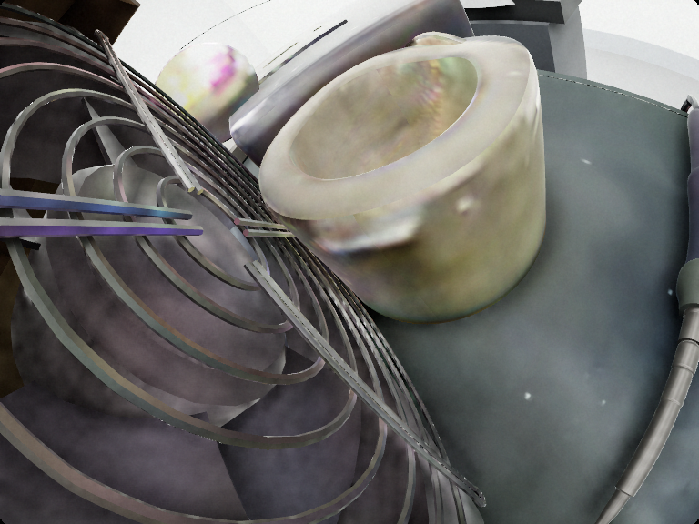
How long would a straight line from the surface at <136, 163> to the hollow cylinder at pixel <377, 171> be? Answer in inches. Round it.
Answer: Roughly 4 inches.
Depth estimate for the surface at <431, 63>, please. Answer in inches. Round it.
Answer: Roughly 4 inches.
Which has the lower depth value, the hollow cylinder at pixel <377, 171> or the surface at <351, 64>?
Answer: The hollow cylinder at pixel <377, 171>.
Depth reading at the surface at <136, 163>? Answer in inches. Round it.
Answer: Roughly 4 inches.
Please compute the straight-line distance between the surface at <585, 331> and the surface at <390, 298>. Answer in inches. Round it.
Answer: Roughly 3 inches.
Between the surface at <431, 63> and the surface at <515, 299>, how far is it? Answer in inches. Round it.
Answer: Roughly 4 inches.
Report the depth value at the surface at <390, 298>. Answer in inches. Round it.
Answer: Roughly 4 inches.
